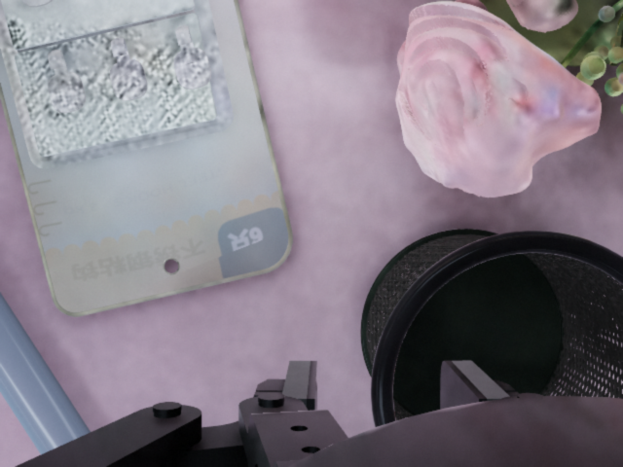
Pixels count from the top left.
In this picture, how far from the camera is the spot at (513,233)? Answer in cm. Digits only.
20.2
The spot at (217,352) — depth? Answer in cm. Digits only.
30.0
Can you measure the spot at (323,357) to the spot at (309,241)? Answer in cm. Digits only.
4.8
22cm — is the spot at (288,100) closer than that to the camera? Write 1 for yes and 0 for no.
0
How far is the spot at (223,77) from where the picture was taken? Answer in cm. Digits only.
29.2
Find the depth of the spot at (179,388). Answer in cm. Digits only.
30.0
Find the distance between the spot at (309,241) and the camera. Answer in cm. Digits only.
29.8
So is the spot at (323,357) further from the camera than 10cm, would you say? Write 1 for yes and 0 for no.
1
